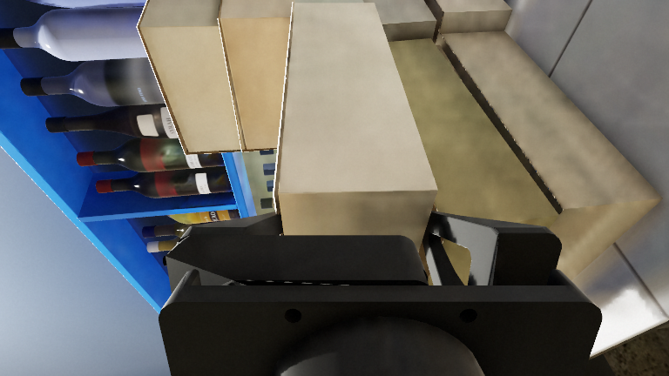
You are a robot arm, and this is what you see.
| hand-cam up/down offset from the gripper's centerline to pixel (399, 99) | 2.2 inches up |
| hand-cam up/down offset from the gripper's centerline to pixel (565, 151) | 0.6 inches up |
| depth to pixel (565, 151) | 9.8 inches |
